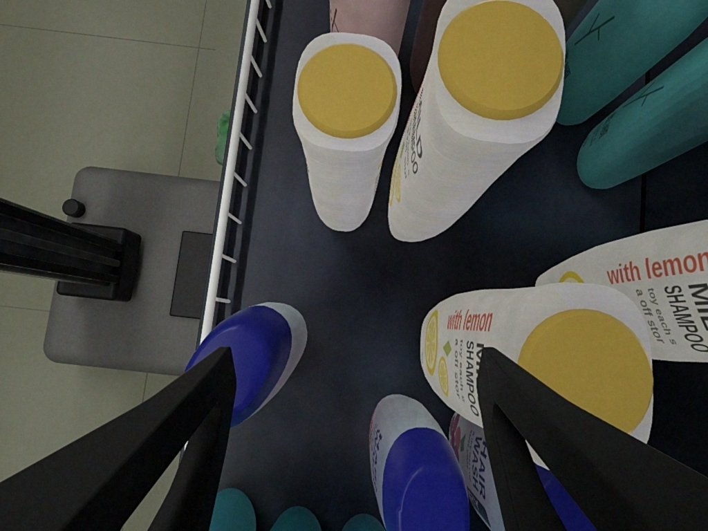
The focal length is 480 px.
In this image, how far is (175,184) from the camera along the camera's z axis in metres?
1.13

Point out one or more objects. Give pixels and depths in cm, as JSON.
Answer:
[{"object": "white bottle", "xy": [339, 207], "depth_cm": 26.6}, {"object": "teal bottle", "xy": [682, 124], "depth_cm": 26.2}]

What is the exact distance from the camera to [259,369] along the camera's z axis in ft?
0.65

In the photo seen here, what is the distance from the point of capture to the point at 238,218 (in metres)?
0.37

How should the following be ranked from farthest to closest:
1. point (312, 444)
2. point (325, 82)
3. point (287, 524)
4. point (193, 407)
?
point (312, 444)
point (287, 524)
point (325, 82)
point (193, 407)

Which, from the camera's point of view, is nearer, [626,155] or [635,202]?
[626,155]

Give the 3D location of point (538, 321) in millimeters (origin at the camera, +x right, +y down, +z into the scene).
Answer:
(58, 18, 151)

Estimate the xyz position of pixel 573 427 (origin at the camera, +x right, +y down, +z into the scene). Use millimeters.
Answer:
(38, 28, 82)

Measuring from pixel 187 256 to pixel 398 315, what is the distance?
852 millimetres

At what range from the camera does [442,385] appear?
0.846ft

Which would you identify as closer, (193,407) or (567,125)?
(193,407)

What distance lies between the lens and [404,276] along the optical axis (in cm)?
36.8

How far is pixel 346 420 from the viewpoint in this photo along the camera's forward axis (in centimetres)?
35.4

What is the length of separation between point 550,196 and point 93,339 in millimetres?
1050

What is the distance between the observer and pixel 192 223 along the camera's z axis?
3.672 feet

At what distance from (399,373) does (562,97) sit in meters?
0.24

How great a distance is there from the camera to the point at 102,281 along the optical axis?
0.96 meters

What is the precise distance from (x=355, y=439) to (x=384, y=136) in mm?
243
